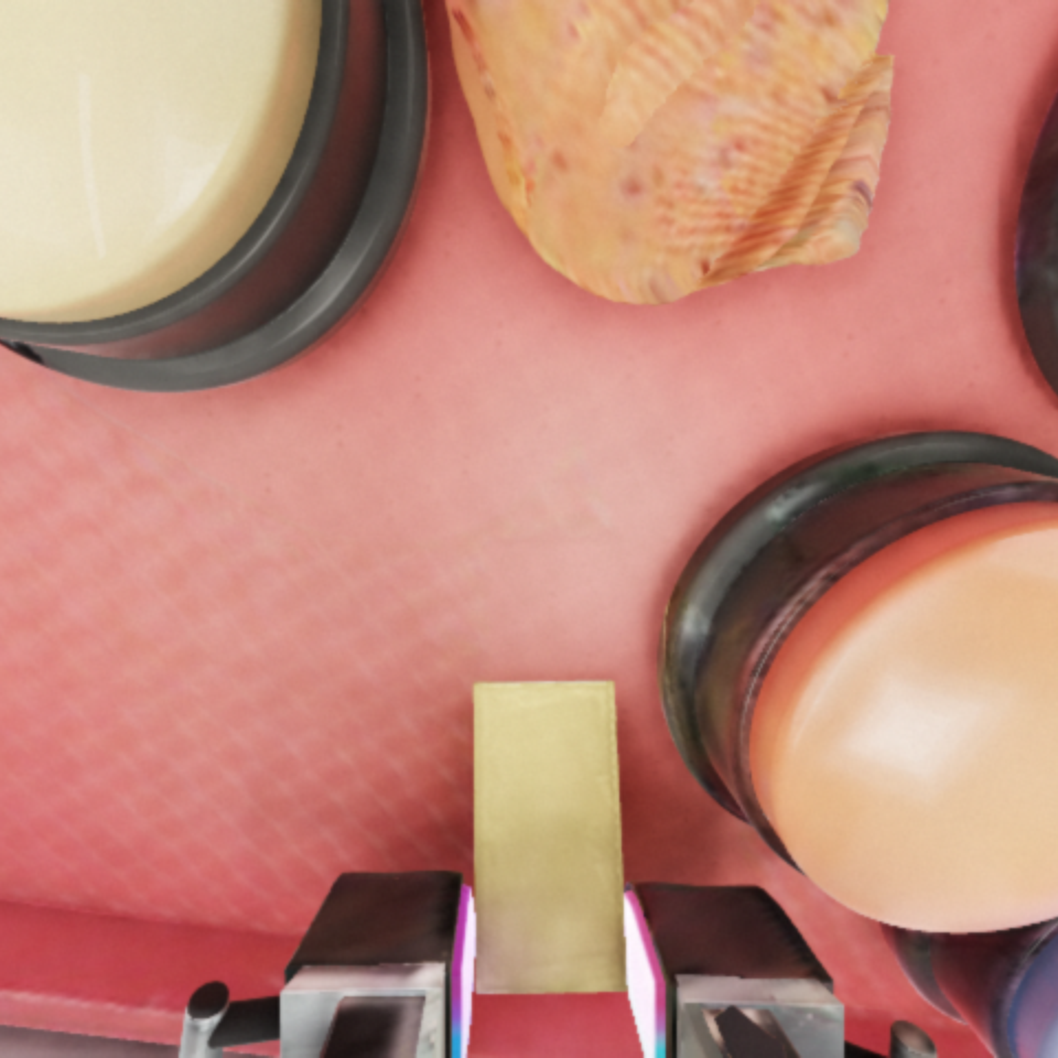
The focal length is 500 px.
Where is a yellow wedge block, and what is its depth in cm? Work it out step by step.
Location: (547, 776)
Opposite edges: (474, 838), (621, 834)
Size in the image = sqrt((621 - 474)**2 + (838 - 834)**2) = 147 px
True size ~ 3.0 cm
Depth = focal length * true size / size in the image = 500 * 3.0 / 147 = 10.2 cm
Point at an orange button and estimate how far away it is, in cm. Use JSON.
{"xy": [940, 704], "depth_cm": 6.4}
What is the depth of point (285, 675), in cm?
10.5
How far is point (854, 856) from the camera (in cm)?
7.3
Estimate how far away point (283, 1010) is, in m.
0.075
